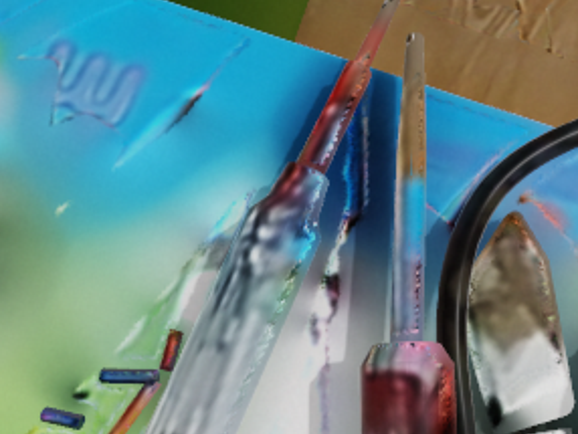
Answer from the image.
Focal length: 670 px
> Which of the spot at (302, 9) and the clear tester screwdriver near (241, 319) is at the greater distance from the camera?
the spot at (302, 9)
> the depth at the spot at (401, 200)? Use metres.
0.139 m
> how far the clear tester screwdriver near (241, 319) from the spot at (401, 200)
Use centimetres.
4.1 cm
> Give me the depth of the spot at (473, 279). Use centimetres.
14.1 cm
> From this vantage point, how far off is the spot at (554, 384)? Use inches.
5.2 in
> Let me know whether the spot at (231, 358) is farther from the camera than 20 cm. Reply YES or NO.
NO
